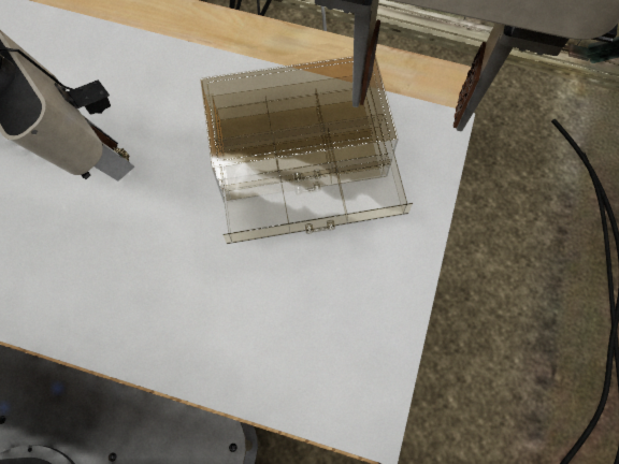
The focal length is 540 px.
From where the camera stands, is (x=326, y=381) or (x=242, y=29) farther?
(x=242, y=29)

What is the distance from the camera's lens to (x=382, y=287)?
69.4 cm

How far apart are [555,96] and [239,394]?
128.0 cm

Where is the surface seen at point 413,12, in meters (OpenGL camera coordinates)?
(0.301, 0.636, -1.551)

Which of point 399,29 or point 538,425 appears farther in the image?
point 399,29

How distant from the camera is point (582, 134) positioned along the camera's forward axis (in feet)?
4.75

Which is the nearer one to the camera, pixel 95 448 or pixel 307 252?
pixel 307 252

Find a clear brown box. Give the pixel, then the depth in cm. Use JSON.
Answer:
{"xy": [312, 141], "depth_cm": 65.8}

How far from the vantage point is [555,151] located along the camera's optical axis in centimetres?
142.8

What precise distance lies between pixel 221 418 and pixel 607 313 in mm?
954

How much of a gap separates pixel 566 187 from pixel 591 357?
43.5 centimetres

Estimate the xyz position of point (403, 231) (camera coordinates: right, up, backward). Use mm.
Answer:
(127, 1, -722)

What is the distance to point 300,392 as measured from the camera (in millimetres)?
647

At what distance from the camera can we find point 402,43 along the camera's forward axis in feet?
5.11

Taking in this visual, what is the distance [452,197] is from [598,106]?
1.00 meters

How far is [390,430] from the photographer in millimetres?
632

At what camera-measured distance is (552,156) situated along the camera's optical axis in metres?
1.42

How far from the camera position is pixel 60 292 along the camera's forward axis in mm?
692
